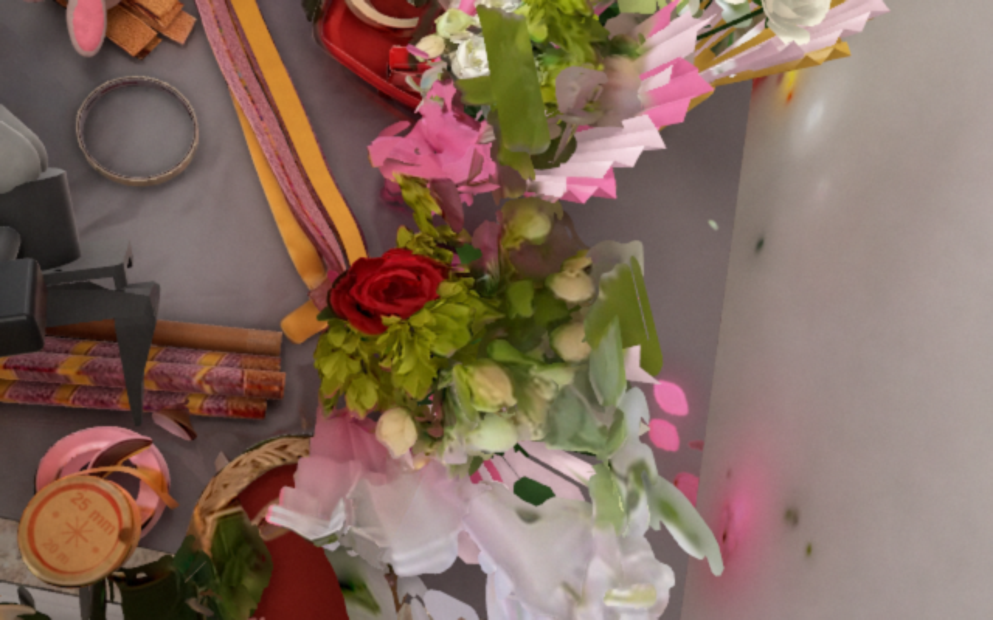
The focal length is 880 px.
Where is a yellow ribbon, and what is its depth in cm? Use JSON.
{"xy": [300, 253], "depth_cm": 63.7}
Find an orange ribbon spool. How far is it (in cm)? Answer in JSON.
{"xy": [87, 546], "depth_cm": 50.1}
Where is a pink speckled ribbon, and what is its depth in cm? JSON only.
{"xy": [216, 33], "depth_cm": 65.8}
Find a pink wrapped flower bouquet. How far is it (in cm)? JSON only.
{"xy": [474, 366], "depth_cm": 43.5}
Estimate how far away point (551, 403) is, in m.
0.429
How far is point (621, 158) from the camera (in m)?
0.456
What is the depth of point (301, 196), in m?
0.645
